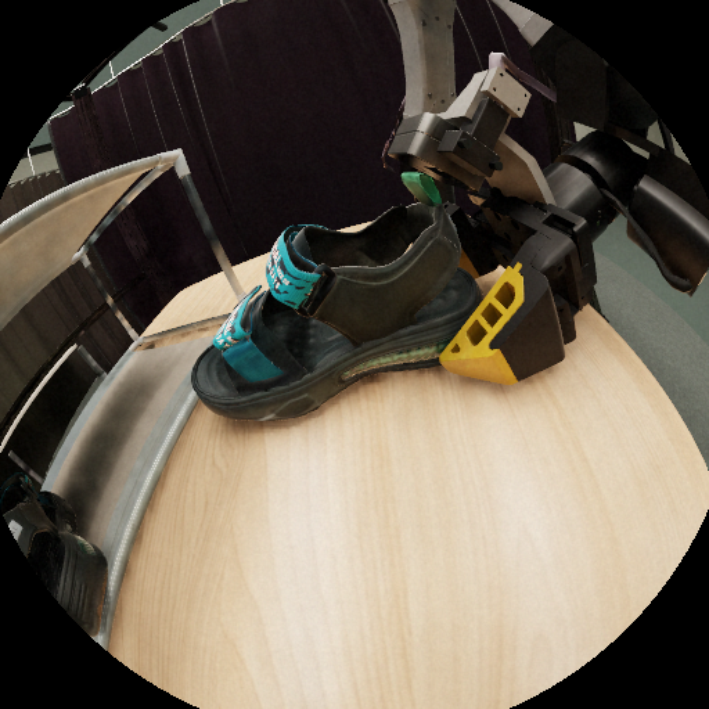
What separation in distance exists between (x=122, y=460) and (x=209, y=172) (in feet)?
4.99

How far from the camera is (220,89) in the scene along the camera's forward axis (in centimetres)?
75.8

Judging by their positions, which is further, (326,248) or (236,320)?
(326,248)

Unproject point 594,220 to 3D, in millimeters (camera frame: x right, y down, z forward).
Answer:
(137, -76, 94)

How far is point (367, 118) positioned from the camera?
0.91 metres

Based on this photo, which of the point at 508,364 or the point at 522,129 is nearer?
the point at 508,364

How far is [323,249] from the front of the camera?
15.1cm

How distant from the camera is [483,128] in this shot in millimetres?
68

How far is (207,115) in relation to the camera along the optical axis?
2.720 feet

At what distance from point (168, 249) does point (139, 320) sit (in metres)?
0.48

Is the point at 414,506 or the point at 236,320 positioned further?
the point at 236,320

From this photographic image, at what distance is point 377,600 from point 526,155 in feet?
0.64

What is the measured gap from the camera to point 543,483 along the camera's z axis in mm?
84

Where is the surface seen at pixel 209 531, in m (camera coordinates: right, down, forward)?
(-0.077, 0.094, 0.106)

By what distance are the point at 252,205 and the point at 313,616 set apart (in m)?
1.53

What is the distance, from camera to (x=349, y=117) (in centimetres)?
91.9

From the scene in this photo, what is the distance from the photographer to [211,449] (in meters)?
0.15

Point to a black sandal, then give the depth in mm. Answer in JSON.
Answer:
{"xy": [298, 330], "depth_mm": 172}
